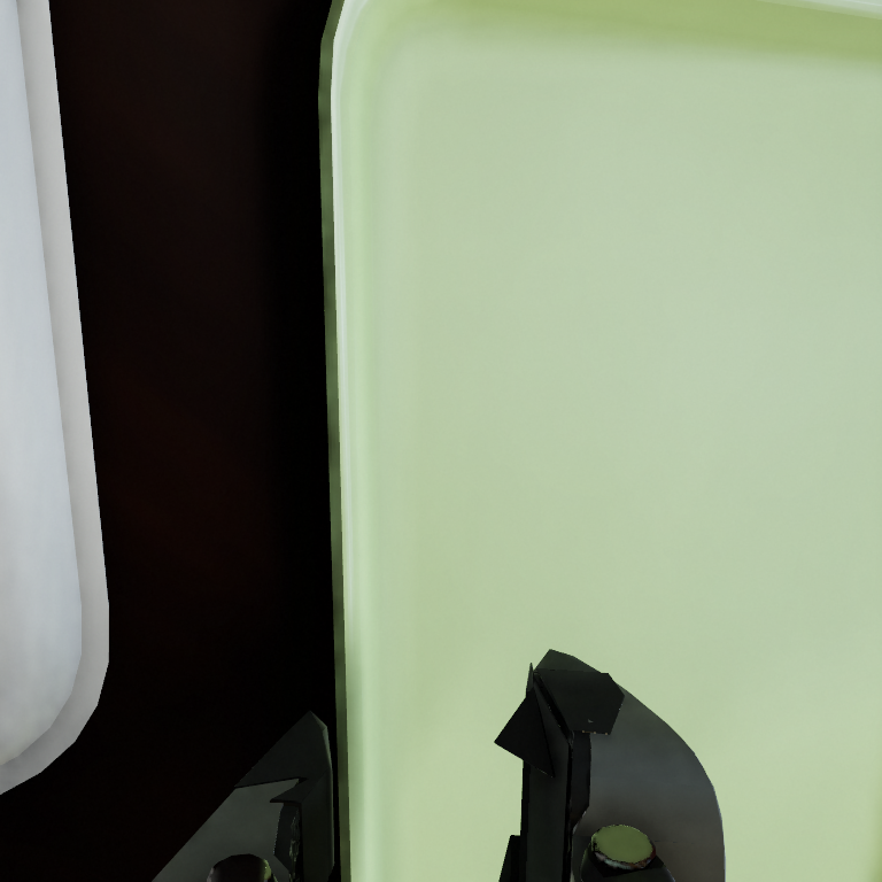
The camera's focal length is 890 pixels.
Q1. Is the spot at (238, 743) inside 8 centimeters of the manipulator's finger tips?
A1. Yes

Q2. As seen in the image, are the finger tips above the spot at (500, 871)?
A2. Yes

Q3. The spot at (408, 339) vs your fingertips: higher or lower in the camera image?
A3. Higher

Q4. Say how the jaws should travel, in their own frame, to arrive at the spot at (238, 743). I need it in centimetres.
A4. Left 3.9 centimeters, down 1.0 centimeters, forward 2.0 centimeters

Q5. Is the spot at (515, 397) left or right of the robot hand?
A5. Right

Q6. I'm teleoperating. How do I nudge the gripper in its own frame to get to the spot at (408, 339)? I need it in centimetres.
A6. Left 0.2 centimeters, up 7.4 centimeters, forward 3.6 centimeters

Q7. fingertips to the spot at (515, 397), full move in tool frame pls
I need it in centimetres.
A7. Right 2.1 centimeters, up 5.9 centimeters, forward 4.9 centimeters

